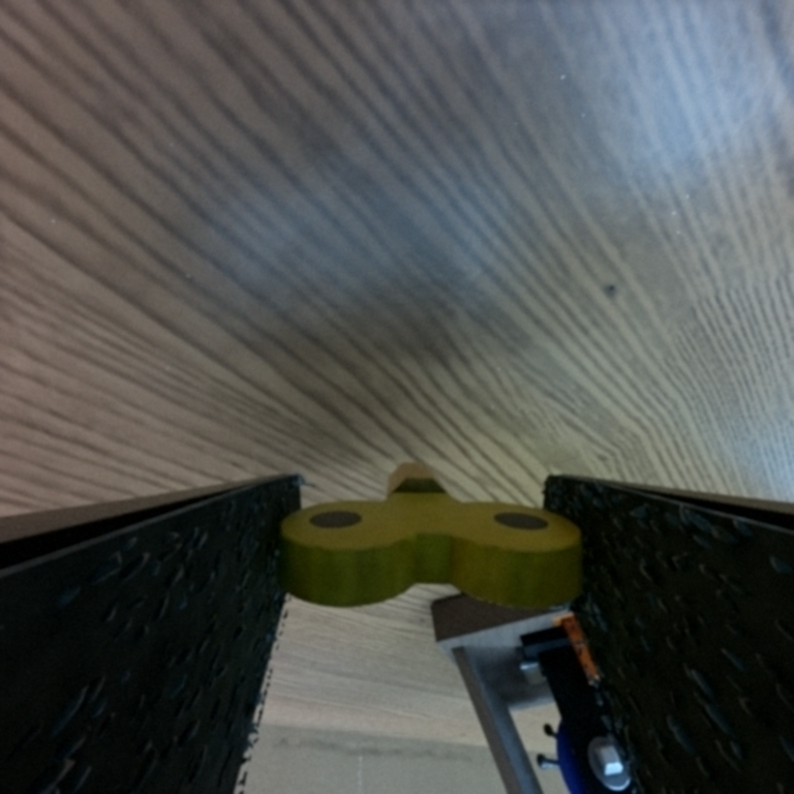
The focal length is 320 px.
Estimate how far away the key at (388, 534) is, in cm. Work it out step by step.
Actual size ≈ 4.6 cm
Edge pixels: (279, 534), (581, 536)
Size in pixels = √((581 - 279)² + (536 - 534)²) = 302 px
Depth = focal length × actual size / size in pixels = 320 × 4.6 / 302 = 4.9 cm
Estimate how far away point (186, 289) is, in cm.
9.6
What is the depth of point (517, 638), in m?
0.21
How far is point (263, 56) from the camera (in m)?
0.07
